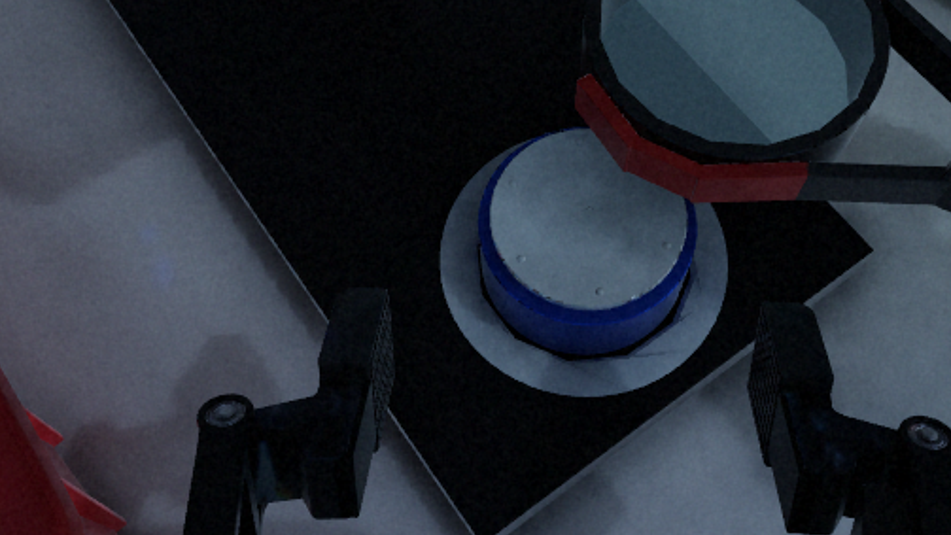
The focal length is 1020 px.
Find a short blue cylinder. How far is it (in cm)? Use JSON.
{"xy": [554, 214], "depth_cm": 20.0}
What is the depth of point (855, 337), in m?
0.225
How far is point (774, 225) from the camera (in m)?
0.222
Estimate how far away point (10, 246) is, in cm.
23.1
